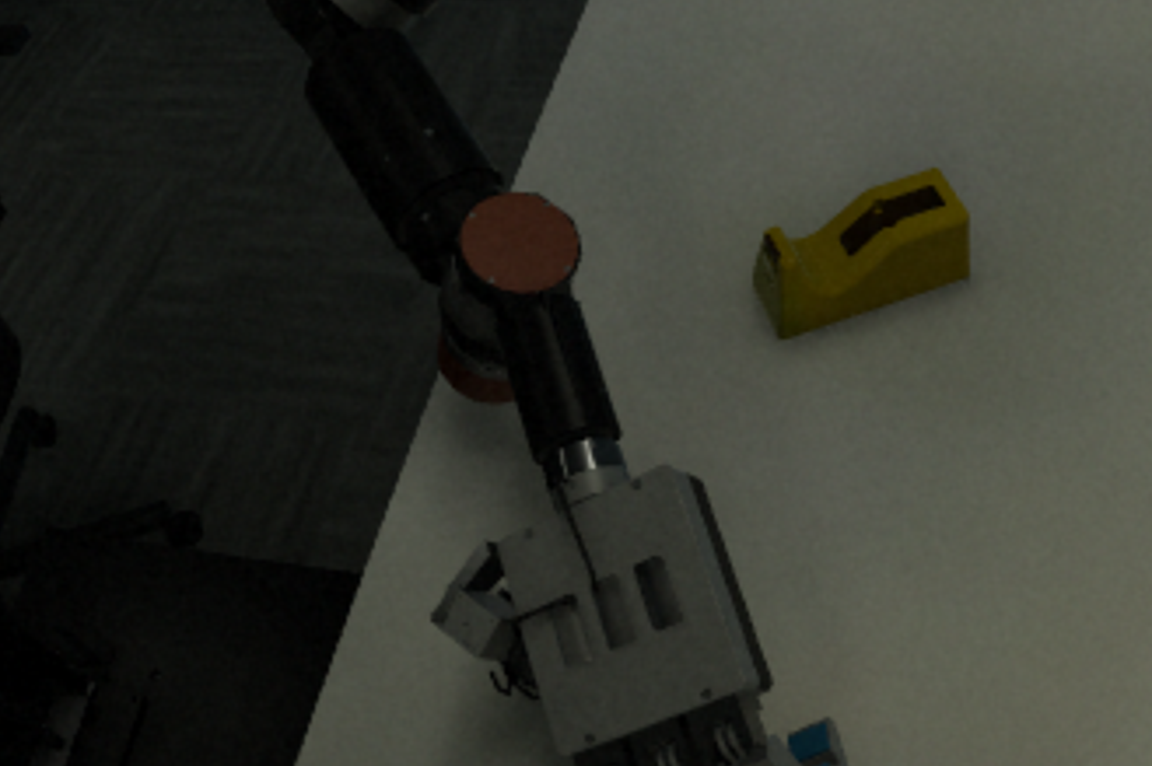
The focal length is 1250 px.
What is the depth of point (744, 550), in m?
0.775
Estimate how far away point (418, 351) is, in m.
1.887
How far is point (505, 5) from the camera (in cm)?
241.6
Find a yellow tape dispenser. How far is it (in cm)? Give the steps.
Position in the image: (919, 218)
Opposite edges: (753, 289), (969, 216)
Span in the image = sqrt((969 - 753)**2 + (289 - 216)**2) = 228 px
Physical span ~ 16.3 cm
Depth = focal length * physical span / span in the image = 1250 * 16.3 / 228 = 89.4 cm
